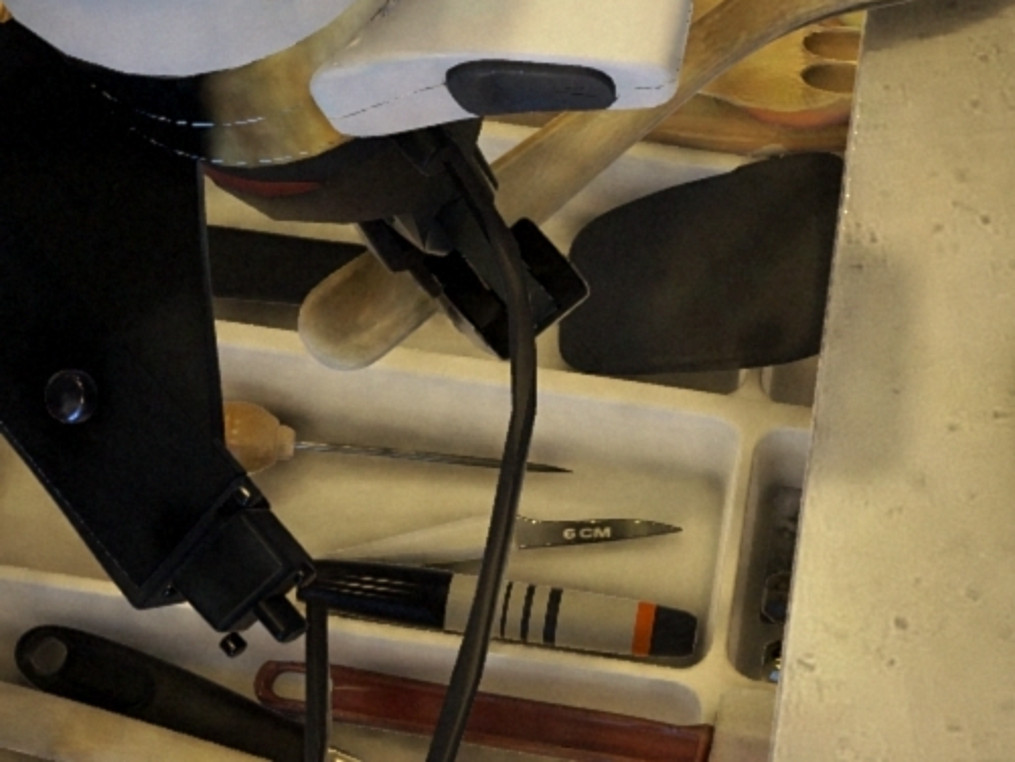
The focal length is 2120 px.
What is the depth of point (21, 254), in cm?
41.1
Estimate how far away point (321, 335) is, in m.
0.580
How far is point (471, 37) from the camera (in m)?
0.384
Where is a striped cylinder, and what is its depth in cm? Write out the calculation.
Pixel: (554, 604)
Edge pixels: (592, 650), (600, 594)
Size in the image = sqrt((600 - 592)**2 + (650 - 594)**2) = 57 px
Actual size ~ 1.9 cm
Distance from the camera = focal length * actual size / size in the image = 2120 * 1.9 / 57 = 70.7 cm
